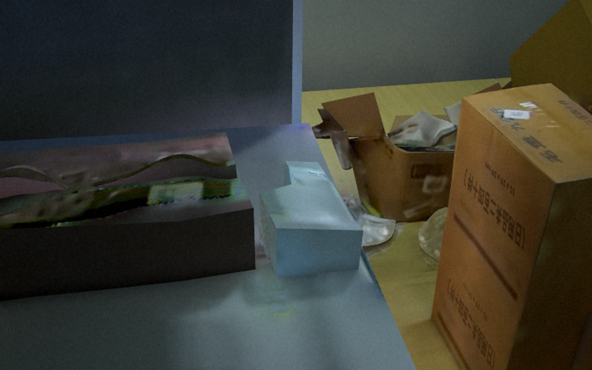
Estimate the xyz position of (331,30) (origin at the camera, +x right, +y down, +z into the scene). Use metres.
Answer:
(0.147, -0.635, 2.520)

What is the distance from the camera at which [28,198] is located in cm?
44.0

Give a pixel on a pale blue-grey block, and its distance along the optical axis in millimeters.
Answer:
[325,227], 434 millimeters

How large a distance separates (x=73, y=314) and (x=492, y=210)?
885 millimetres

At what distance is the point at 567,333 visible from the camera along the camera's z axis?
1.144 meters

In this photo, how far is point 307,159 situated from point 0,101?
304 mm

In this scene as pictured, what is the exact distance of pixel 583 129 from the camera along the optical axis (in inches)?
42.22

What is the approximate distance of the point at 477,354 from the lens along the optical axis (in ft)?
4.192

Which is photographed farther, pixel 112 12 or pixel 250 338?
pixel 112 12

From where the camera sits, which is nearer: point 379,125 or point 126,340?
point 126,340

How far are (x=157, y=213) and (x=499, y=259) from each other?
866mm

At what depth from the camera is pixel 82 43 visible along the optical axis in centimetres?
58.0

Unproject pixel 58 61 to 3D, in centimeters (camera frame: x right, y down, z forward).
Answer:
(-22.6, -11.8, 58.5)

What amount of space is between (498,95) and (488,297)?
15.36 inches

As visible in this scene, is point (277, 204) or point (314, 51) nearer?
point (277, 204)

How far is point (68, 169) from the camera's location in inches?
18.28

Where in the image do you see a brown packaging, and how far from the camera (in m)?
[325,129], 1.674 m

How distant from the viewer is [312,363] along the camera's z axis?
0.383m

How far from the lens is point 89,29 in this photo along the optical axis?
0.573m
